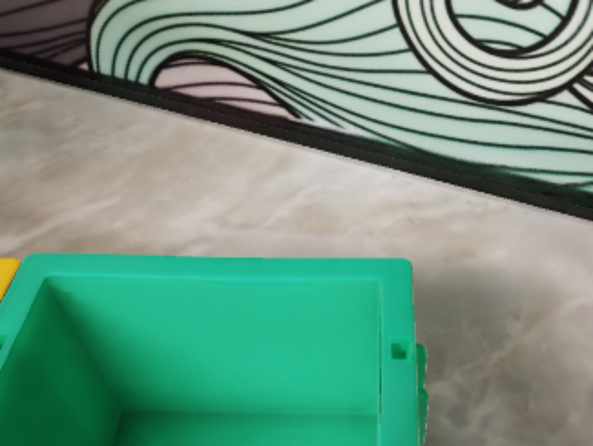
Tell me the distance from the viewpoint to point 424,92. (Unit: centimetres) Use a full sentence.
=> Point 424,92 is at a depth of 37.2 cm.
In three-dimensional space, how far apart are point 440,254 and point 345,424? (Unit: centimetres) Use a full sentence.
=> Point 440,254 and point 345,424 sit about 9.9 cm from each other.
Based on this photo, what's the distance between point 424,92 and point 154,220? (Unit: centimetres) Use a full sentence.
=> From point 424,92 to point 154,220 it is 16.2 cm.
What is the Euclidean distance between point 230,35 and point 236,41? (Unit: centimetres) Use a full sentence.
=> Taking depth into account, point 230,35 and point 236,41 are 0.4 cm apart.
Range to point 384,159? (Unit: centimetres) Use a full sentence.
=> Seen from the camera, point 384,159 lies at a depth of 37.6 cm.
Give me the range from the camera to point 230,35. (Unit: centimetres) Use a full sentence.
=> Point 230,35 appears at a camera distance of 41.3 cm.
